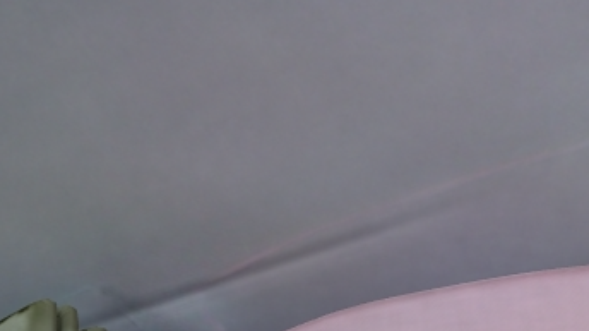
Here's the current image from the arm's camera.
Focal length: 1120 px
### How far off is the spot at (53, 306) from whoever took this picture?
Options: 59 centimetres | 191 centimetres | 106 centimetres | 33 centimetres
33 centimetres

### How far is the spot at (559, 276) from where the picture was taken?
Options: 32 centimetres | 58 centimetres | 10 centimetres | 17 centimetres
32 centimetres

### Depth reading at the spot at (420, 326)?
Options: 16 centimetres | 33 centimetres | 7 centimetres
33 centimetres

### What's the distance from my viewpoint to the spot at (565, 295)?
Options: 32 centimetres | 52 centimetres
32 centimetres

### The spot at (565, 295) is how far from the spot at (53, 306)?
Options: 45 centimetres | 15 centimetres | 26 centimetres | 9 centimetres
15 centimetres

